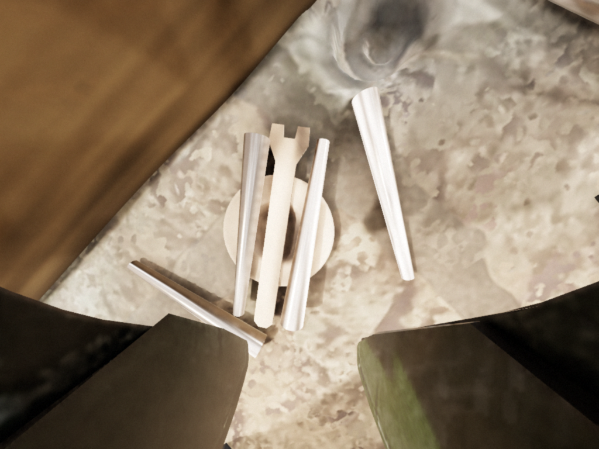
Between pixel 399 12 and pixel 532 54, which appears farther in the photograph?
pixel 399 12

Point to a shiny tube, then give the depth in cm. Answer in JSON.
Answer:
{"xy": [300, 289], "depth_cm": 14.5}

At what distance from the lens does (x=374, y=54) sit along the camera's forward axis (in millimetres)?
189

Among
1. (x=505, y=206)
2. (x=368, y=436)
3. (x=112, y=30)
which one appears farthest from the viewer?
(x=368, y=436)

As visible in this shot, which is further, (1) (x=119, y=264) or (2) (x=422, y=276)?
(1) (x=119, y=264)

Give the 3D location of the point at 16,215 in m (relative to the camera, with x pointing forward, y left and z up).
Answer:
(0.126, 0.200, 0.006)

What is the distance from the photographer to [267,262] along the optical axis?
0.161 m

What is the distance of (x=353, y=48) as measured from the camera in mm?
180

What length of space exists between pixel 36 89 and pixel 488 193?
29.7cm

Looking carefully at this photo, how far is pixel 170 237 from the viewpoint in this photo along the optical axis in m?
0.184

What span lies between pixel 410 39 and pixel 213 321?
319 millimetres

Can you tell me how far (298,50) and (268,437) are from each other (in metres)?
0.388

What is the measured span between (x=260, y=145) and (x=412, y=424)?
0.153 meters

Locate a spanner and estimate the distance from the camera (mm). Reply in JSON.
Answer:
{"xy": [285, 156], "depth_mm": 150}

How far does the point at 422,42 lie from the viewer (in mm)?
151

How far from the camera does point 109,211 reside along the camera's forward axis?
0.588 ft

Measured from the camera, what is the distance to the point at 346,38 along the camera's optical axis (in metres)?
0.179

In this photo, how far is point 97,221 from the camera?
17.9 centimetres

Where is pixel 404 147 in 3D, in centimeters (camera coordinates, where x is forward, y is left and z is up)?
(15.3, -9.0, 6.6)
